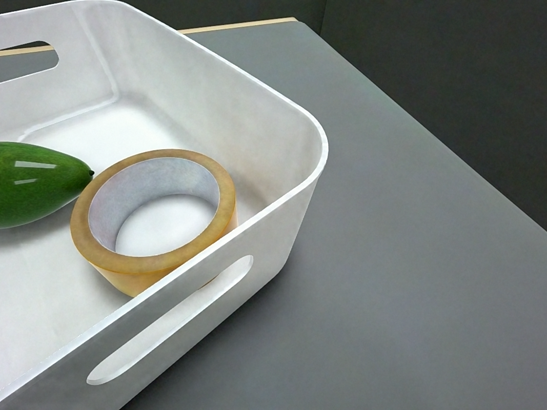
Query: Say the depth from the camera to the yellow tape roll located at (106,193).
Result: 17.3 centimeters
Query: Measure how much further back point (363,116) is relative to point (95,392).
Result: 20.6 centimeters
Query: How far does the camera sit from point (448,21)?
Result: 44.5 centimeters
